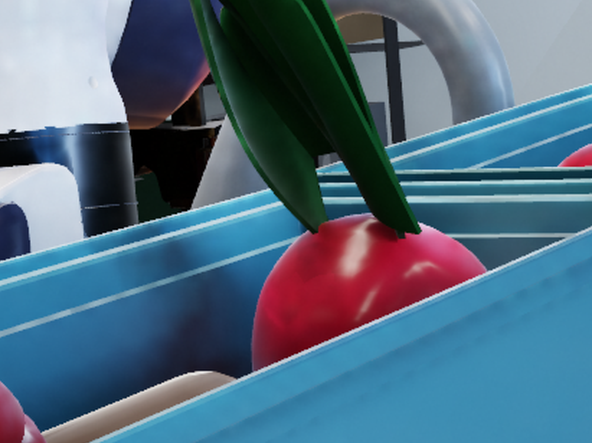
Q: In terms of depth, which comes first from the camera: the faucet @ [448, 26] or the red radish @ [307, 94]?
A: The red radish.
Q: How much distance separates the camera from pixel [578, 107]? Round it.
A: About 68 cm.
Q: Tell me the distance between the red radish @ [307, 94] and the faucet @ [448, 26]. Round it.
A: About 26 cm.
